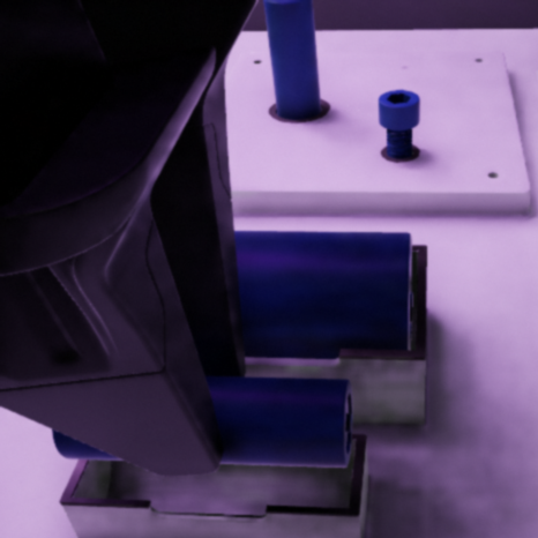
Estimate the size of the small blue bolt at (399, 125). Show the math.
True size ~ 2.1 cm
Endpoints: (399, 90), (399, 159)
Size in pixels = 159 - 90 = 69 px
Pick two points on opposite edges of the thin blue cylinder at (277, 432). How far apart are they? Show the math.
True size ~ 1.5 cm
Endpoints: (277, 465), (279, 377)
Size in pixels = sqrt((279 - 277)**2 + (465 - 377)**2) = 88 px
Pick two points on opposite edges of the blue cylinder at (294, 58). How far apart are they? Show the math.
True size ~ 1.6 cm
Endpoints: (271, 61), (317, 56)
Size in pixels = sqrt((317 - 271)**2 + (61 - 56)**2) = 46 px
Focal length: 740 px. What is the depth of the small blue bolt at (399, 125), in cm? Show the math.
Depth = focal length * true size / size in pixels = 740 * 2.1 / 69 = 22.5 cm
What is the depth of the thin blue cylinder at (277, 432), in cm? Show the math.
Depth = focal length * true size / size in pixels = 740 * 1.5 / 88 = 12.6 cm
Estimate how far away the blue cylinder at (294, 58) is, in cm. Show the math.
Depth = focal length * true size / size in pixels = 740 * 1.6 / 46 = 25.7 cm
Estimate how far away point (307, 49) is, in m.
0.25
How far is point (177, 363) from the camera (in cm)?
9.8
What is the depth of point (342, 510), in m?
0.13
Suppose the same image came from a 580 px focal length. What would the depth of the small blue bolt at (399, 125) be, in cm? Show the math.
Depth = focal length * true size / size in pixels = 580 * 2.1 / 69 = 17.7 cm
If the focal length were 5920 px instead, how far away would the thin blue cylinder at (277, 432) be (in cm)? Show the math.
Depth = focal length * true size / size in pixels = 5920 * 1.5 / 88 = 100.9 cm
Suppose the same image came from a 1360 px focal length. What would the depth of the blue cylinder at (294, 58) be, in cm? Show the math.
Depth = focal length * true size / size in pixels = 1360 * 1.6 / 46 = 47.3 cm
